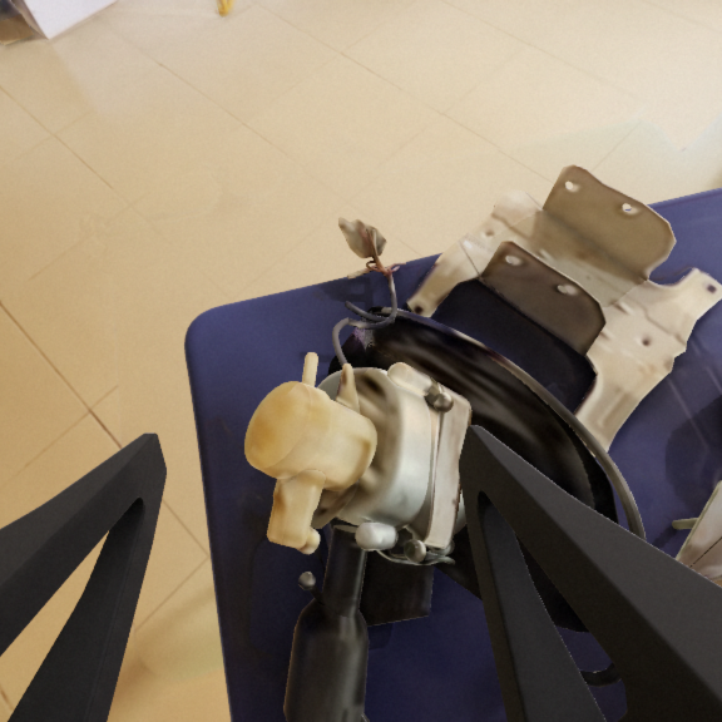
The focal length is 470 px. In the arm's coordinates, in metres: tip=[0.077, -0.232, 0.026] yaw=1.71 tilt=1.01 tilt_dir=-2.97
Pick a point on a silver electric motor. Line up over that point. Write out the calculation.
Silver electric motor: pixel (380, 418)
Going straight down, the gripper lands at: (327, 491)
Offset right in the picture ≈ 0.022 m
Offset up in the picture ≈ 0.029 m
Picture right, in the arm's axes = (cos(yaw), sin(yaw)) = (cos(1.71), sin(1.71)) = (-0.139, 0.990)
Picture up, in the arm's axes = (-sin(yaw), cos(yaw)) = (-0.990, -0.139)
Move = offset right × picture right + offset up × picture up = 0.022 × (-0.139, 0.990) + 0.029 × (-0.990, -0.139) = (-0.032, 0.018) m
Goal = tip + move = (0.077, -0.232) + (-0.032, 0.018) = (0.045, -0.214) m
Length of the move = √((-0.032)² + 0.018²) = 0.037 m
Lined up to begin with (within 0.02 m)? 0.037 ≥ 0.02, so no
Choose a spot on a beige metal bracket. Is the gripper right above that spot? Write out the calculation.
Beige metal bracket: pixel (634, 322)
Going straight down, the gripper lands at: (327, 491)
Offset right in the picture ≈ 0.197 m
Offset up in the picture ≈ 0.118 m
Picture right, in the arm's axes = (cos(yaw), sin(yaw)) = (cos(1.71), sin(1.71)) = (-0.139, 0.990)
Picture up, in the arm's axes = (-sin(yaw), cos(yaw)) = (-0.990, -0.139)
Move = offset right × picture right + offset up × picture up = 0.197 × (-0.139, 0.990) + 0.118 × (-0.990, -0.139) = (-0.144, 0.179) m
Goal = tip + move = (0.077, -0.232) + (-0.144, 0.179) = (-0.067, -0.053) m
Length of the move = √((-0.144)² + 0.179²) = 0.230 m
Lined up (within 0.02 m)? 0.230 ≥ 0.02, so no
